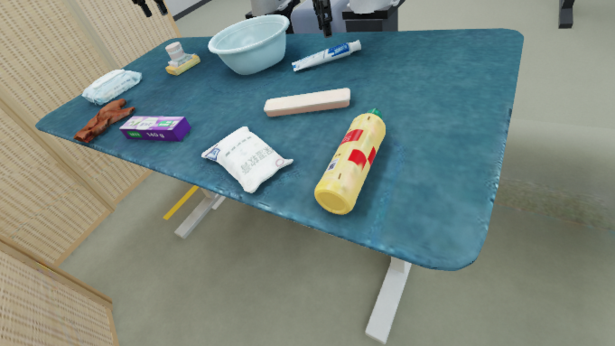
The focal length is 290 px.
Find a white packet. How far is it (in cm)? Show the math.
Position in the image: (246, 153)
Edge pixels: (232, 176), (261, 140)
Apparent size = sqrt((261 - 232)^2 + (176 - 140)^2) = 46 px
Actual size: about 9.8 cm
Depth = focal length * actual size / apparent size = 290 * 9.8 / 46 = 61.8 cm
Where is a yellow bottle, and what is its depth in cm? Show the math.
Position in the image: (364, 133)
Edge pixels: (334, 154), (368, 171)
Apparent size = sqrt((368 - 334)^2 + (171 - 154)^2) = 38 px
Actual size: about 6.0 cm
Depth = focal length * actual size / apparent size = 290 * 6.0 / 38 = 45.8 cm
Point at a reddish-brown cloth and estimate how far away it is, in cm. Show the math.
Position in the image: (104, 122)
Edge pixels: (74, 139), (126, 104)
Apparent size = sqrt((126 - 74)^2 + (139 - 104)^2) = 63 px
Actual size: about 20.2 cm
Depth = focal length * actual size / apparent size = 290 * 20.2 / 63 = 93.0 cm
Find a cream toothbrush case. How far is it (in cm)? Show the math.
Position in the image: (287, 111)
Edge pixels: (267, 115), (349, 103)
Apparent size = sqrt((349 - 267)^2 + (115 - 103)^2) = 83 px
Actual size: about 19.6 cm
Depth = focal length * actual size / apparent size = 290 * 19.6 / 83 = 68.5 cm
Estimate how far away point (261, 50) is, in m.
0.849
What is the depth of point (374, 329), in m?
0.991
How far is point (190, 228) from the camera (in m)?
1.521
